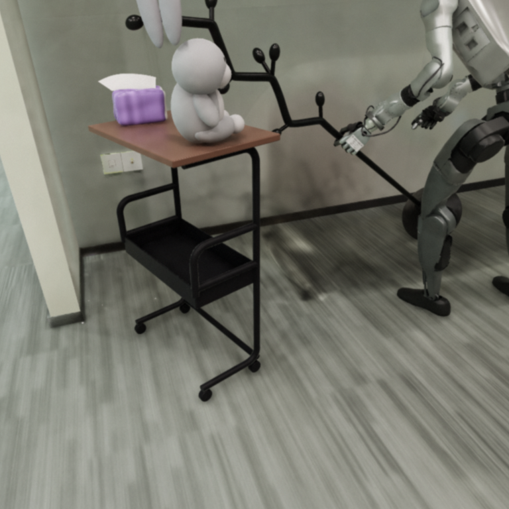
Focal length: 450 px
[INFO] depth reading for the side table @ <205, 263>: 1.4 meters.
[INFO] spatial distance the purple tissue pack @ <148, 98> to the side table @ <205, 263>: 0.5 meters.
